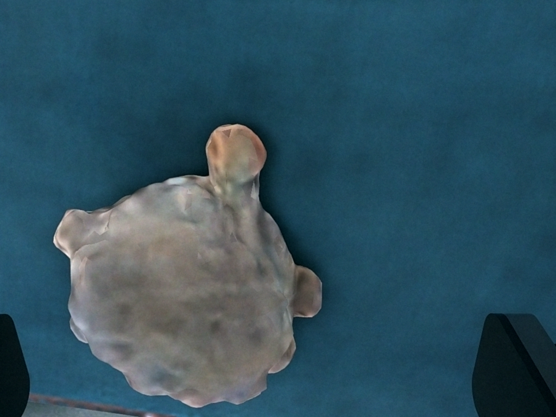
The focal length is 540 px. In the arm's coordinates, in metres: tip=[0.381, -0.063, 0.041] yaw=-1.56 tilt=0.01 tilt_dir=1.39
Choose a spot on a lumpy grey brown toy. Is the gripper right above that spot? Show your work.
Lumpy grey brown toy: pixel (163, 248)
Spot straight below the gripper: (262, 186)
Error right in the image ≈ -0.023 m
Error up in the image ≈ 0.001 m
Image right, in the arm's axes = (cos(yaw), sin(yaw)) = (cos(-1.56), sin(-1.56)) = (0.011, -1.000)
Image up, in the arm's axes = (-sin(yaw), cos(yaw)) = (1.000, 0.011)
Move = error right · image right + error up · image up = -0.023 · (0.011, -1.000) + 0.001 · (1.000, 0.011) = (0.001, 0.023) m
New position = tip + move = (0.381, -0.063) + (0.001, 0.023) = (0.382, -0.040) m
Distance to move = √(0.001² + 0.023²) = 0.023 m
Lined up (within 0.02 m)? 0.023 ≥ 0.02, so no
